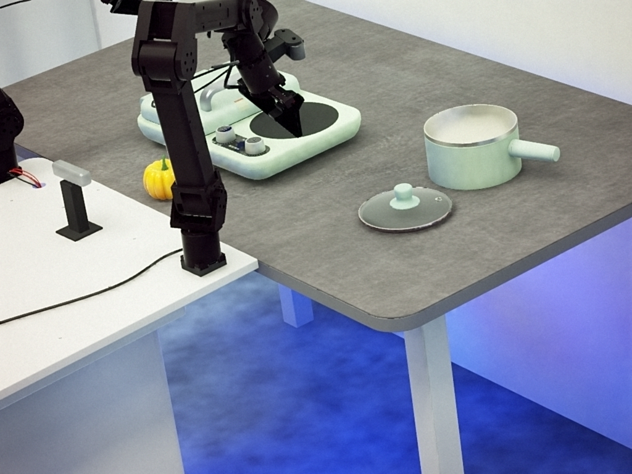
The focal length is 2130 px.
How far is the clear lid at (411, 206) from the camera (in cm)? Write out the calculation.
Actual size: about 15.8 cm
Edges: (358, 217), (451, 199)
Size in pixels = sqrt((451 - 358)^2 + (217 - 199)^2) = 95 px
Depth = focal length * actual size / size in pixels = 2130 * 15.8 / 95 = 354.3 cm
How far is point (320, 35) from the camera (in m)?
4.296
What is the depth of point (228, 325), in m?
4.853
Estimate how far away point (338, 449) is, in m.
4.322
